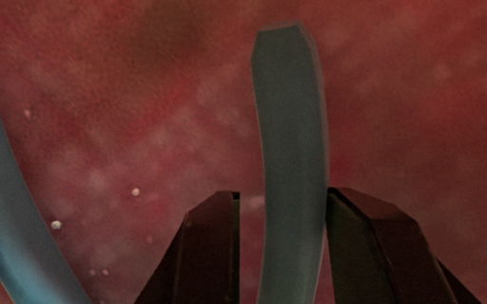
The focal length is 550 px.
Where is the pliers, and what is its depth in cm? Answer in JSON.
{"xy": [295, 108], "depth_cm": 9.6}
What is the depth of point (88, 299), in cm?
14.4
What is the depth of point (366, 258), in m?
0.08
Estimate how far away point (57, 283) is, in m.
0.14
